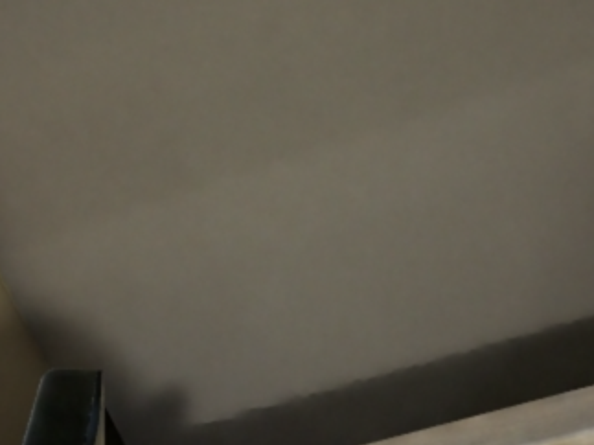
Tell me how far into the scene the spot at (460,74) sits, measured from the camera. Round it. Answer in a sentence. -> Measured from the camera, the spot at (460,74) is 0.40 metres away.
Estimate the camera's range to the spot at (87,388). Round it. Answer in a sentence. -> The distance between the camera and the spot at (87,388) comes out to 0.15 metres.
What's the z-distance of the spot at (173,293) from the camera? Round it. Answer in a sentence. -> In camera coordinates, the spot at (173,293) has a depth of 0.45 metres.
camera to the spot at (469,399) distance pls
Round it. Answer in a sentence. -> From the lens, the spot at (469,399) is about 0.45 metres away.
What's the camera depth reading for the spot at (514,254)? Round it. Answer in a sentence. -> In camera coordinates, the spot at (514,254) has a depth of 0.43 metres.
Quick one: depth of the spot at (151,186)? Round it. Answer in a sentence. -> The z-distance from the camera to the spot at (151,186) is 0.43 metres.
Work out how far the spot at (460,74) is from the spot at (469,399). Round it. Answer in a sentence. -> A straight line from the spot at (460,74) to the spot at (469,399) would be 0.11 metres long.
